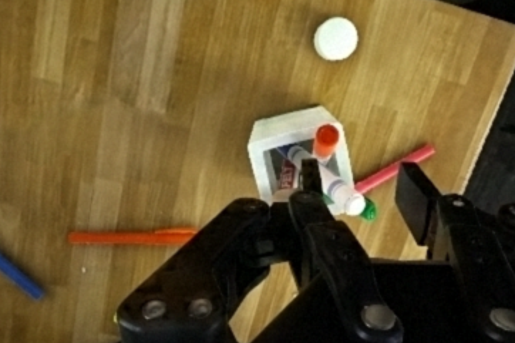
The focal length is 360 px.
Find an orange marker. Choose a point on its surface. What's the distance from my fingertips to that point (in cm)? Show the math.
Where the fingertips would meet: at (357, 177), depth ≈ 17.1 cm
Orange marker: at (86, 239), depth ≈ 35.5 cm
Ahead = object depth - fingertip depth = 35.5 - 17.1 = 18.4 cm
Right of the fingertips ≈ -23.4 cm
Down from the fingertips ≈ 7.1 cm
Straight-line distance = sqrt(ahead^2 + right^2 + down^2) = sqrt(18.4^2 + (-23.4)^2 + 7.1^2) = 30.6 cm
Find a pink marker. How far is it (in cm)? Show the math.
Location: (391, 170)
Edge pixels: (364, 186), (433, 148)
Apparent span = sqrt((433 - 364)^2 + (186 - 148)^2) = 79 px
True span ≈ 7.5 cm
Distance = focal length * true span / apparent span = 360 * 7.5 / 79 = 34.2 cm
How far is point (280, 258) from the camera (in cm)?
12.4
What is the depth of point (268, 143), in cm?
25.0
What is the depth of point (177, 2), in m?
0.312
